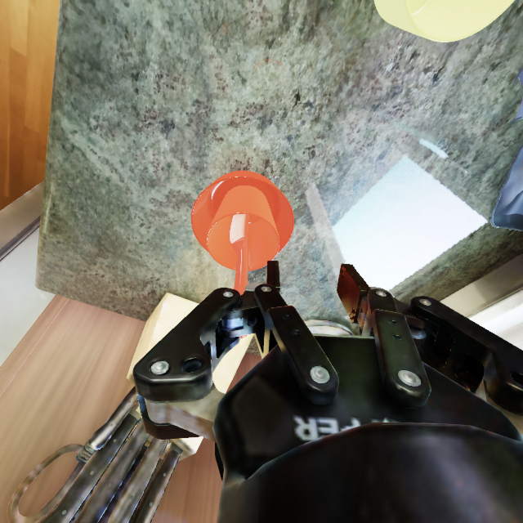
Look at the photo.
**What's the distance from my viewpoint to the surface at column 136, row 449?**
0.287 m.

**What's the distance from my viewpoint to the surface at column 510, row 221?**
0.352 m.

**What's the distance from my viewpoint to the surface at column 519, row 179?**
0.312 m.

**The surface at column 510, row 221 sideways from the fingers: how far?**
0.308 m to the right, more or less.

**Is the gripper currently to the right of the surface at column 136, row 449, so that it must move left? Answer yes or no.**
yes

**You're trying to reach the surface at column 519, row 179. Move left or right?**
Right, judging by the image.

